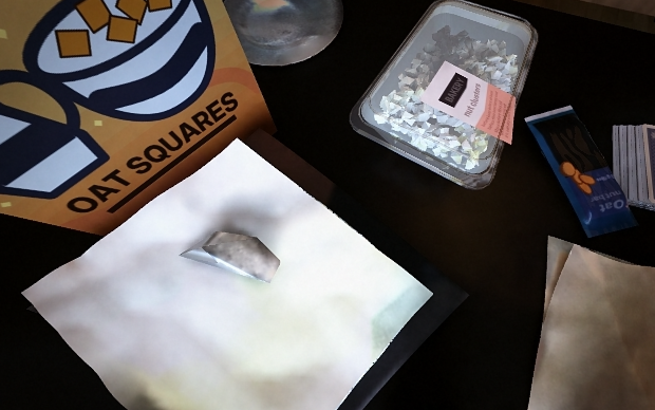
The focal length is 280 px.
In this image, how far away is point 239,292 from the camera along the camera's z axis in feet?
0.63

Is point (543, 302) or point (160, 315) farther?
point (543, 302)

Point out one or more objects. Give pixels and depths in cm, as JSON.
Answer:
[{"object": "clear plastic snack container", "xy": [483, 67], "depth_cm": 24.2}, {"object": "blue snack packet", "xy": [575, 156], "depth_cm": 27.2}]

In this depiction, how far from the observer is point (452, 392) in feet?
0.76

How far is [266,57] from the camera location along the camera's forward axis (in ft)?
1.13

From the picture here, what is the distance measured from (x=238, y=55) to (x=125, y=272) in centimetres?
18.2

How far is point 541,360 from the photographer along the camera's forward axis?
0.23 meters

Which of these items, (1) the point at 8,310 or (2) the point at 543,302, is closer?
(2) the point at 543,302

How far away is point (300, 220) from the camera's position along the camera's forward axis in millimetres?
204

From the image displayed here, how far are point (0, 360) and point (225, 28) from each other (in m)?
0.36

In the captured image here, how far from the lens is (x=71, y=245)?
0.955 ft

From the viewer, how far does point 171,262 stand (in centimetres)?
20.2

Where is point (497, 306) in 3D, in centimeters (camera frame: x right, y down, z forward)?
(15.3, 9.2, 25.1)

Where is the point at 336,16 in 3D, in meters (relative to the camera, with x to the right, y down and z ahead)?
(0.011, -0.244, 0.359)

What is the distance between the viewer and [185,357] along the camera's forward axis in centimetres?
17.6

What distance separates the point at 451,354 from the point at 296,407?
0.15 meters

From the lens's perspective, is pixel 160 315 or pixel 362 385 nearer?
pixel 160 315

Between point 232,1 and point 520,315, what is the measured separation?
0.50 meters
